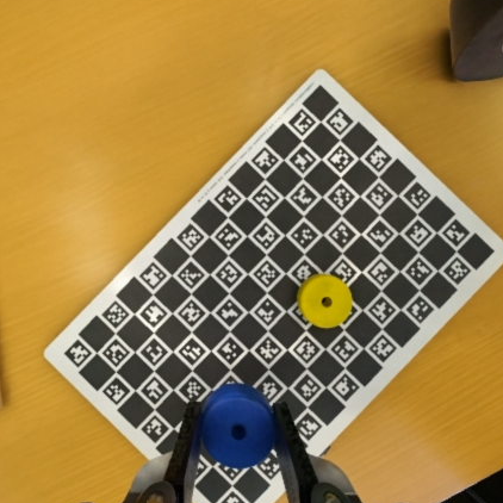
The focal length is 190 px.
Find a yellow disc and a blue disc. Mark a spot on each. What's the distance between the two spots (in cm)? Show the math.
Yellow disc: at (317, 316), depth ≈ 13.2 cm
Blue disc: at (223, 434), depth ≈ 9.4 cm
Offset across the image ≈ 8.0 cm
Depth offset = 13.2 − 9.4 = 3.8 cm
Straight-line distance = √(offset across the image² + depth offset²) = √(8.0² + 3.8²) = 8.9 cm
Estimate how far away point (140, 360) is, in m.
0.141
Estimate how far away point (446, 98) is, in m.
0.159
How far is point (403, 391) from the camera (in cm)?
16.7
